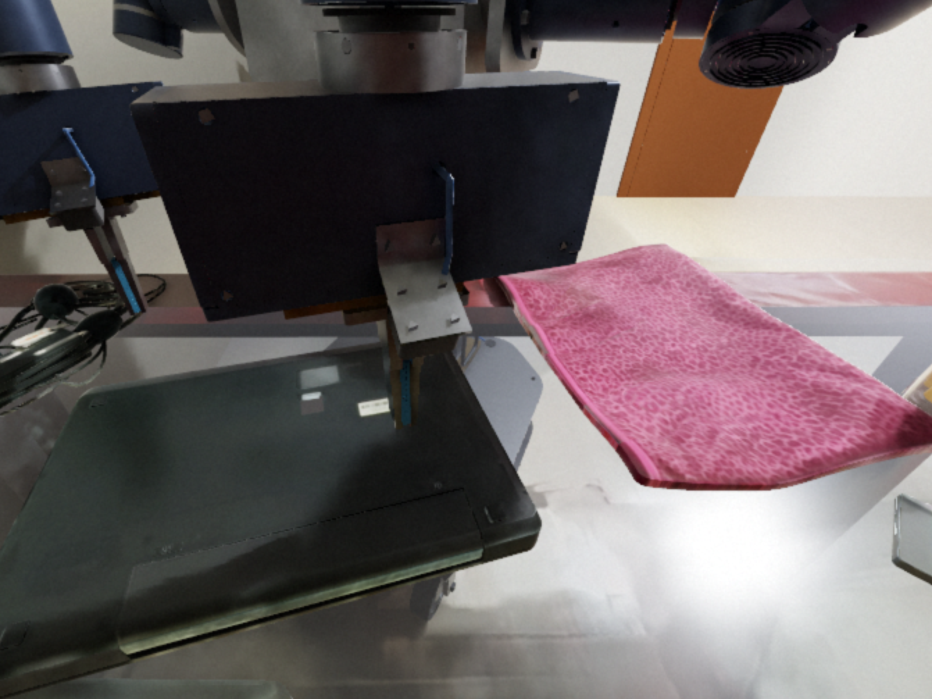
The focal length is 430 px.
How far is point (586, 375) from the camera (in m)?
0.43
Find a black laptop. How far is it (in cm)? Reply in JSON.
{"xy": [292, 459], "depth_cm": 31.7}
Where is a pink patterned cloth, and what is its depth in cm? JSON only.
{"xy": [622, 334], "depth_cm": 48.2}
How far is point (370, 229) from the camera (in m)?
0.16
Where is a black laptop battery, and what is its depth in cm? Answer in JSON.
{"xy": [295, 562], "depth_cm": 25.7}
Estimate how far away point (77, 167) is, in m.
0.31
